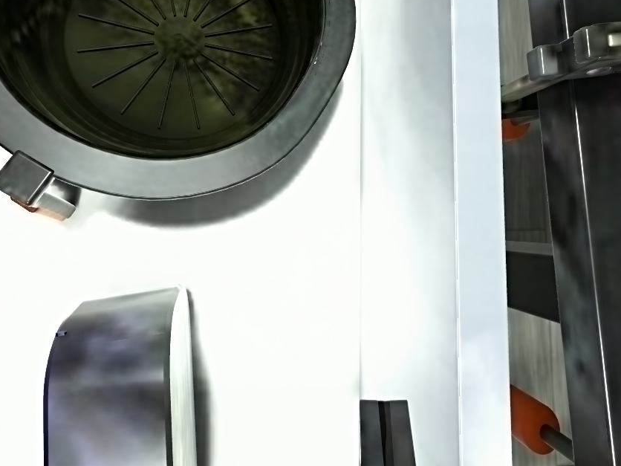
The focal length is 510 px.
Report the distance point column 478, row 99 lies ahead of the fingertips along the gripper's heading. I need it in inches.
Roughly 2.4in
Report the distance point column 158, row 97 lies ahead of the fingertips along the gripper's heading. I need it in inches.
Roughly 6.4in
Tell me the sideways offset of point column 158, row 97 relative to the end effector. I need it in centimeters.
Left by 11.9cm
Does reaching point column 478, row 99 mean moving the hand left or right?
Right
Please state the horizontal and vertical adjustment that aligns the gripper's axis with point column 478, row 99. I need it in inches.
Right by 1.4in, up by 3.4in
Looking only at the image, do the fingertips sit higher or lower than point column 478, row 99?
Lower
